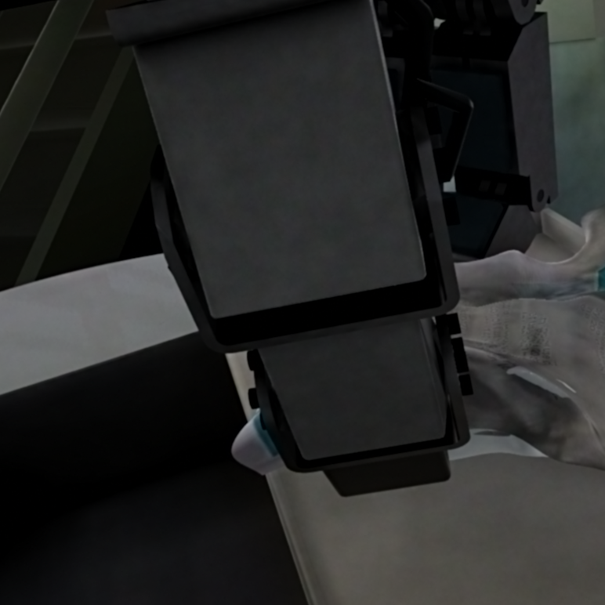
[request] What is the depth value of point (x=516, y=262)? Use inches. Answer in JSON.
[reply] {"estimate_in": 9.9}
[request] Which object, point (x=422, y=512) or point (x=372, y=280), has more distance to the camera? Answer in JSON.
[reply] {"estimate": "point (x=422, y=512)"}
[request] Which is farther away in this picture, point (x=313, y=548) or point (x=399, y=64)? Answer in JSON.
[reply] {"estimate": "point (x=399, y=64)"}
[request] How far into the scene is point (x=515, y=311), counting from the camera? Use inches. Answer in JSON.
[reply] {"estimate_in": 8.7}
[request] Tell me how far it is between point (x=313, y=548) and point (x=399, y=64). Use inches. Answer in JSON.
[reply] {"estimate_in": 5.3}
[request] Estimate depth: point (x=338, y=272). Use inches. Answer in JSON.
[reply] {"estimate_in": 5.5}
